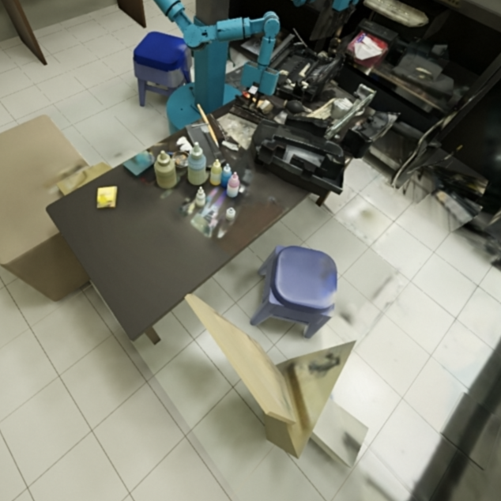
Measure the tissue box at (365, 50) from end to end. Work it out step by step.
Real size ≈ 21.8 cm
Opposite edges: (350, 42), (382, 60)
Apparent size = √((382 − 350)² + (60 − 42)²) = 37 px
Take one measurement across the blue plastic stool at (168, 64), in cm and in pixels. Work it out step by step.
Real size ≈ 42.6 cm
Opposite edges: (133, 71), (191, 60)
Apparent size = √((191 − 133)² + (71 − 60)²) = 59 px
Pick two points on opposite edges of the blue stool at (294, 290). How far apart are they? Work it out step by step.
Real size ≈ 32.0 cm
Opposite edges: (263, 286), (336, 297)
Apparent size = √((336 − 263)² + (297 − 286)²) = 74 px
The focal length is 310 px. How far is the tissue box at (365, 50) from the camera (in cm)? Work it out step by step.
Distance = focal length × real size ÷ apparent size = 310 × 21.8 ÷ 37 = 182.6 cm
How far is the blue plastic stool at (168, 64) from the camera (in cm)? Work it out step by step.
Distance = focal length × real size ÷ apparent size = 310 × 42.6 ÷ 59 = 223.8 cm
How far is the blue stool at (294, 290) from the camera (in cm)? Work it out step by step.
Distance = focal length × real size ÷ apparent size = 310 × 32.0 ÷ 74 = 134.1 cm
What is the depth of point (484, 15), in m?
1.337
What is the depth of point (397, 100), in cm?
198.6
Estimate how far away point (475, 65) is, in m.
1.960
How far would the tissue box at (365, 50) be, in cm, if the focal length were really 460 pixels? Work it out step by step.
Distance = focal length × real size ÷ apparent size = 460 × 21.8 ÷ 37 = 271.0 cm
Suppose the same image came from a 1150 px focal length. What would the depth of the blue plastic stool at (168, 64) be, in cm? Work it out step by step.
Distance = focal length × real size ÷ apparent size = 1150 × 42.6 ÷ 59 = 830.3 cm
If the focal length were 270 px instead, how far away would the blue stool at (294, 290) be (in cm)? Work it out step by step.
Distance = focal length × real size ÷ apparent size = 270 × 32.0 ÷ 74 = 116.8 cm
